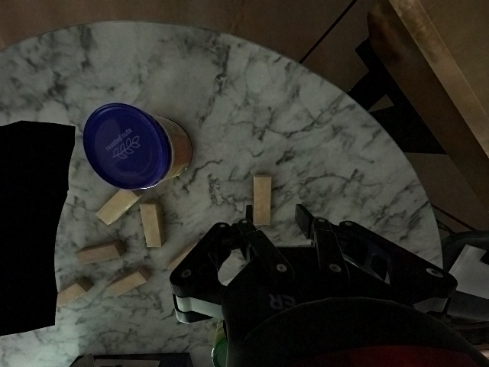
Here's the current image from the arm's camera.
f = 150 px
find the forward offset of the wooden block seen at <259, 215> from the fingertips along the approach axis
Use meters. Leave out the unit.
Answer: 0.044
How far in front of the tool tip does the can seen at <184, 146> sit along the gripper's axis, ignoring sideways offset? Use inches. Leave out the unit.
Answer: 1.3
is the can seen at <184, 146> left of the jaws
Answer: yep
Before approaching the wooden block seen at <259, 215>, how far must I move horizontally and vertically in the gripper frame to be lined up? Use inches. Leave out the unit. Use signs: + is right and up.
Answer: [-0.5, -1.1]
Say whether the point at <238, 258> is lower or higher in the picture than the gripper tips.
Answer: lower
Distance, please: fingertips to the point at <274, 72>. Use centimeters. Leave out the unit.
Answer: 17.6
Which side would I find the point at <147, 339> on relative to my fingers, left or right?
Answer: left
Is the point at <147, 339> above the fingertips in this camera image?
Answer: nope
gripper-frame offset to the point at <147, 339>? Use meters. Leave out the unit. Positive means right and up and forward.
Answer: [-0.246, -0.336, 0.059]
